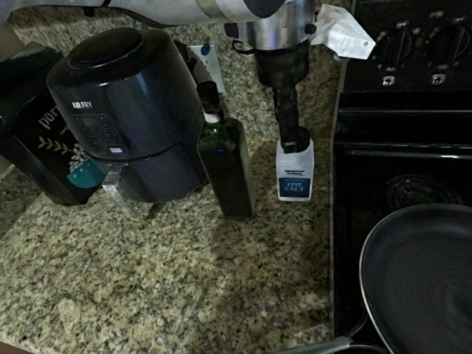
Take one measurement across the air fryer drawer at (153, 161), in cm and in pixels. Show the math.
Physical span ≈ 17.5 cm
Edge pixels: (103, 188), (184, 146)
Span in the image = √((184 - 103)² + (188 - 146)²) = 91 px
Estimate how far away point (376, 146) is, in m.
0.542
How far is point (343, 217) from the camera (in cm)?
45.7
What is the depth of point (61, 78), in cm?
42.0
